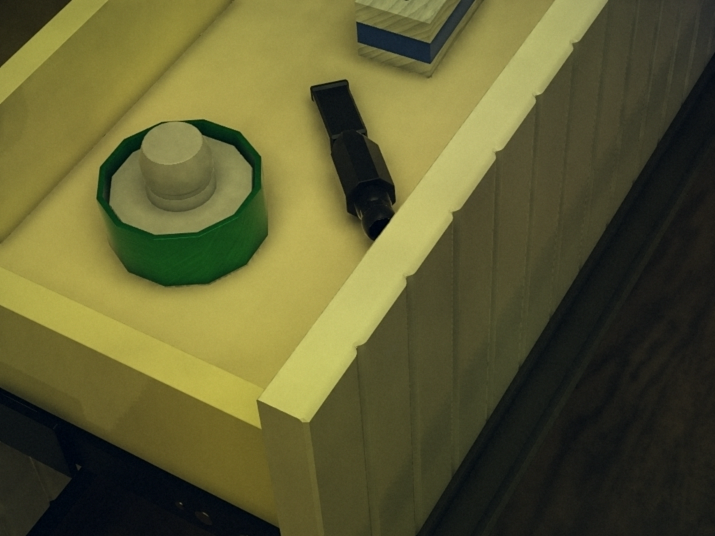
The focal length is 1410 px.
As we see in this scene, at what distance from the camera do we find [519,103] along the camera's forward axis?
1.461 feet

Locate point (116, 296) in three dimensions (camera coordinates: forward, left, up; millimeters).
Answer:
(549, 94, -11)

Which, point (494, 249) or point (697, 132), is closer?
point (494, 249)

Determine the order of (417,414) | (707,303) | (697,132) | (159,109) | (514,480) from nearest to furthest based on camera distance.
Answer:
1. (417,414)
2. (514,480)
3. (159,109)
4. (697,132)
5. (707,303)

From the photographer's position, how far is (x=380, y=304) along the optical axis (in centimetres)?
39.6

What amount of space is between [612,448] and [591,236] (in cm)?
30.8

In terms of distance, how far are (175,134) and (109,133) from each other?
8.0 centimetres

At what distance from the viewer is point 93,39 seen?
0.57 m

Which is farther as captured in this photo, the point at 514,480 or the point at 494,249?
the point at 514,480

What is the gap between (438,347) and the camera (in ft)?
1.48

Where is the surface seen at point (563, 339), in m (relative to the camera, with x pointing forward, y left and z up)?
(0.583, -0.085, -0.030)

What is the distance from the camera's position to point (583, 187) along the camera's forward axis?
1.777ft

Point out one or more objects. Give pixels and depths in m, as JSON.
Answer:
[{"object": "black mouthpiece", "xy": [358, 192], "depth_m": 0.552}]

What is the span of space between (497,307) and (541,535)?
0.36m

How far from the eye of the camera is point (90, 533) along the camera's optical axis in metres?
0.84

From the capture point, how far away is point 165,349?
17.99 inches

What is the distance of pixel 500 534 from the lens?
826 mm

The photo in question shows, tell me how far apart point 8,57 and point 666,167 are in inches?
12.84
